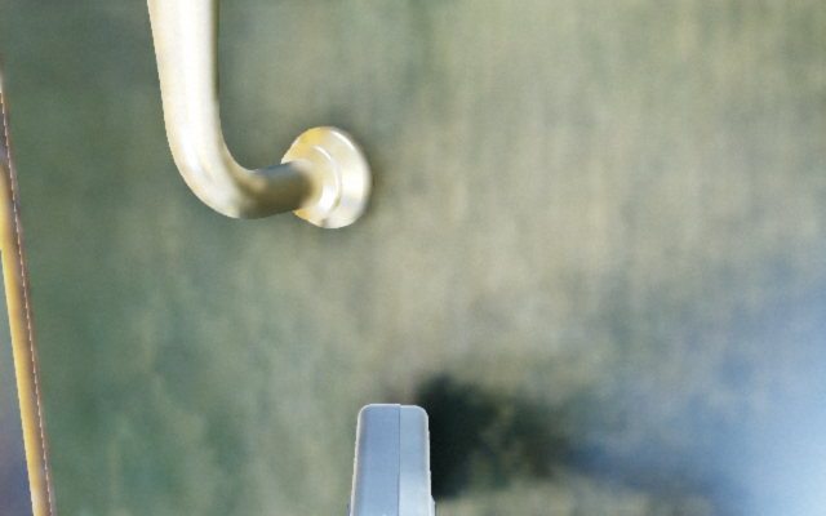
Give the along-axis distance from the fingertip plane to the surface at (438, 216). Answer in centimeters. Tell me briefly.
Still 1 centimeter.
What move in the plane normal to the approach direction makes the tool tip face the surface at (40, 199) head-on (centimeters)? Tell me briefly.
Shift it 7 centimeters left and 2 centimeters up.
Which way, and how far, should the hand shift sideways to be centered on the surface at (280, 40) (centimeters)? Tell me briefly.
2 centimeters left.
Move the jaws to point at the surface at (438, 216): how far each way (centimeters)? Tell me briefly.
Shift 1 centimeter right and 4 centimeters up.
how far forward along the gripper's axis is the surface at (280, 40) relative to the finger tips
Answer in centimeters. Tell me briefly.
Close to 3 centimeters.
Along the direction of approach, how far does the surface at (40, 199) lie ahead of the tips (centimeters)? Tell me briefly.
That'd be 6 centimeters.
